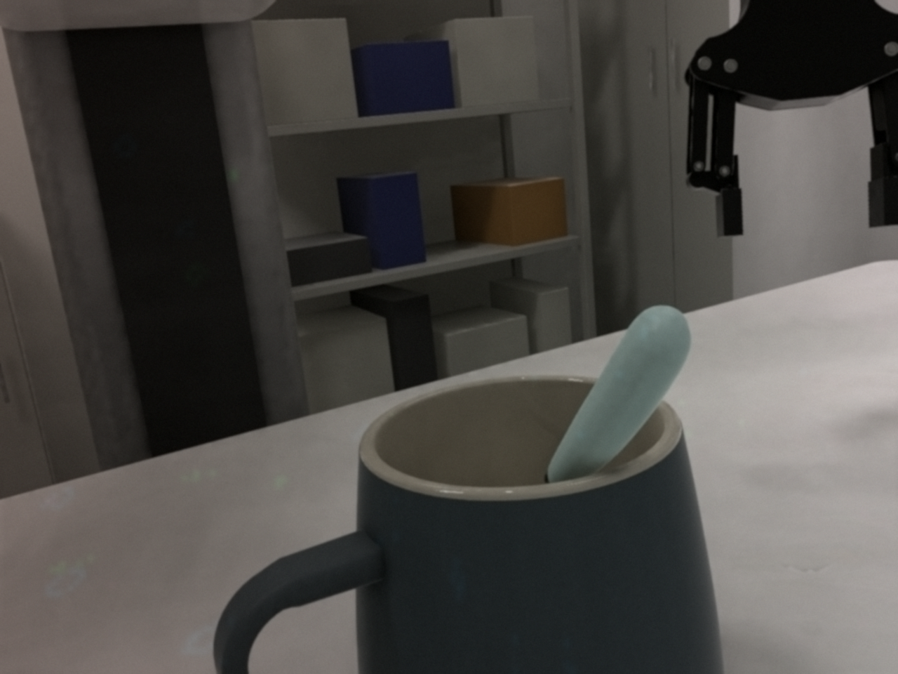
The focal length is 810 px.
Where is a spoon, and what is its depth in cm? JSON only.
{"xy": [612, 394], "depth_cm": 14.8}
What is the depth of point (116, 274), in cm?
59.3
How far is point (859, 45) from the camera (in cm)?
31.7
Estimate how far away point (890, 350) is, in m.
0.482
